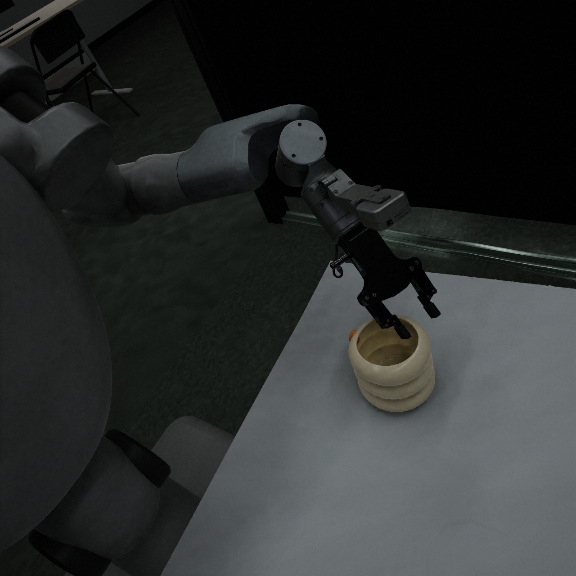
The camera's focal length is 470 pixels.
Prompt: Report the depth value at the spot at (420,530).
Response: 517 mm

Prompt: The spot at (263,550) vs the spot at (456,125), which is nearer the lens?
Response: the spot at (263,550)

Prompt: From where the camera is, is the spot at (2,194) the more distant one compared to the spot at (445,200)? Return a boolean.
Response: false

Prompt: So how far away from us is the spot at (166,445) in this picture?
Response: 1143 mm

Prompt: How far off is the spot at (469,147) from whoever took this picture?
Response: 1396 mm

